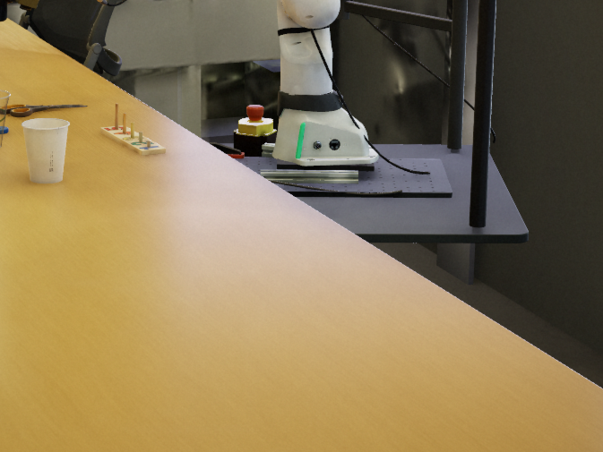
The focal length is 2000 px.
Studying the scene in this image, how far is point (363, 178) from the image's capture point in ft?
13.580

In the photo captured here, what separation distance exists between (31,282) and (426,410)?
0.791 m

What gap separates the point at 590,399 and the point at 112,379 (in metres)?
0.655

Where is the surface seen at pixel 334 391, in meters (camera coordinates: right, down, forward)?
(0.045, 0.226, 2.732)

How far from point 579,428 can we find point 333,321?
51.8cm

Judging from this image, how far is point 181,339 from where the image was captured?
292.3 cm

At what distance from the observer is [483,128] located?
3748mm

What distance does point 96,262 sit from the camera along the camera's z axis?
128.98 inches

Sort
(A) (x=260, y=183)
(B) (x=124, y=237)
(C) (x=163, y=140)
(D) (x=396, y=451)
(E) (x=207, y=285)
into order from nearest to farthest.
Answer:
(D) (x=396, y=451), (E) (x=207, y=285), (B) (x=124, y=237), (A) (x=260, y=183), (C) (x=163, y=140)

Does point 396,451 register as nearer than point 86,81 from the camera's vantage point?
Yes

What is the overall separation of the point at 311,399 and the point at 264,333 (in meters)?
0.275

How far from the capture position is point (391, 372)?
280.7 centimetres

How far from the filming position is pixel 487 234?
379.4 centimetres

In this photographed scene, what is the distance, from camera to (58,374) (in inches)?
109.20

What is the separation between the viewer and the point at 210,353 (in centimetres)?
287.0

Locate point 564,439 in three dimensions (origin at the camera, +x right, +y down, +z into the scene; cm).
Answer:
(33.8, 27.6, 258.1)

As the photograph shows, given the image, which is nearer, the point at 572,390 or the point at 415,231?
the point at 572,390

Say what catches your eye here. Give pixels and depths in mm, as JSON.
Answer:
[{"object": "scissors", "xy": [15, 113], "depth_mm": 4257}, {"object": "white cup", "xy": [39, 154], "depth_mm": 3724}, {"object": "wooden number board", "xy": [135, 140], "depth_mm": 4042}]
